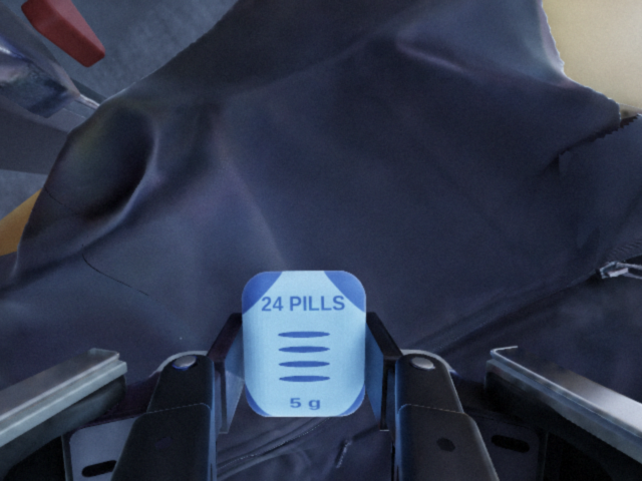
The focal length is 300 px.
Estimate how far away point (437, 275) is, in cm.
18.6
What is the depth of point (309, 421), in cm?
18.8
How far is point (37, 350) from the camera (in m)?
0.168
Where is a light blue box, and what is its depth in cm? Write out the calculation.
Position in the image: (317, 343)
Opposite edges: (303, 270), (303, 416)
Span in pixels = 416 - 270 = 146 px
Real span ≈ 4.9 cm
Depth = focal length × real span / span in pixels = 300 × 4.9 / 146 = 10.1 cm
